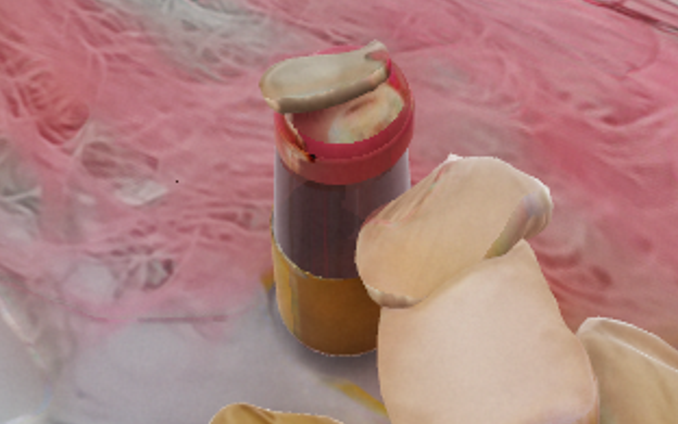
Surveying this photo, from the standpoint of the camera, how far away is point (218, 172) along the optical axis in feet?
5.059

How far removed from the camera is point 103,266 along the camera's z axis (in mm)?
1521

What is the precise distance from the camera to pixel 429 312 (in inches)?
52.80

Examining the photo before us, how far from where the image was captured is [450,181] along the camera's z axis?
1381 millimetres

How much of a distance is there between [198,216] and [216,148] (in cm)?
3.8

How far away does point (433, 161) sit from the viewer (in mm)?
1518

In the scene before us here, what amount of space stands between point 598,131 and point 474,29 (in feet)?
0.284

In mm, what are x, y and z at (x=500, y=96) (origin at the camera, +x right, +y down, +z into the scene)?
(83, -59, 1518)

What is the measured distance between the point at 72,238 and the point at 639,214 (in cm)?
29.1

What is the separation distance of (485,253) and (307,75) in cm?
11.4

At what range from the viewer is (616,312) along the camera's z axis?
1479 mm

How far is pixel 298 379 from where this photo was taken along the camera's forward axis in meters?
1.480

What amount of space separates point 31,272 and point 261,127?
0.141 metres

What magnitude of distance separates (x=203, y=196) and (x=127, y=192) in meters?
0.040

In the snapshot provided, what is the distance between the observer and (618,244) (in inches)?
58.64

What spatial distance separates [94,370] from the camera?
1487mm

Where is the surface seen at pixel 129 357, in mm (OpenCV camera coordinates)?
(-105, 73, 1491)

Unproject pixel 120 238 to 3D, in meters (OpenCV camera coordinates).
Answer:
(-0.112, 0.013, 1.529)
